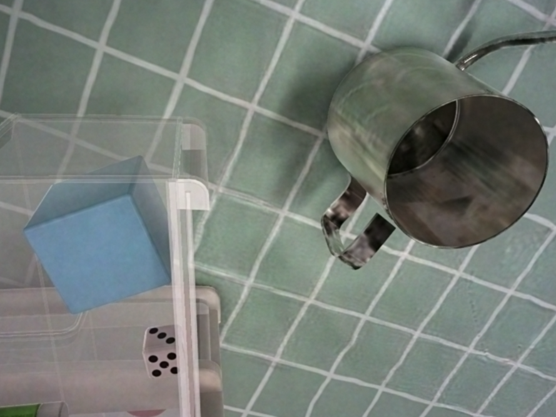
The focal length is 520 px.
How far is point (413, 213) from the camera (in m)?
0.236
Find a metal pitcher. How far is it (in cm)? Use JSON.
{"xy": [436, 176], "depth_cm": 26.3}
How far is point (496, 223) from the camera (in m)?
0.209
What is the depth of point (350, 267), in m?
0.223
